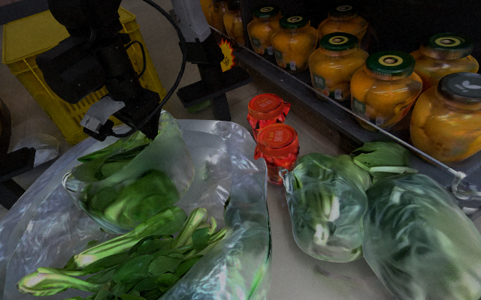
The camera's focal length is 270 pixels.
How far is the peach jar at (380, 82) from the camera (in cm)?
53.2
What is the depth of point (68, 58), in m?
0.374
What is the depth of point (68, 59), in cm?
37.4
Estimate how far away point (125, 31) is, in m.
0.808
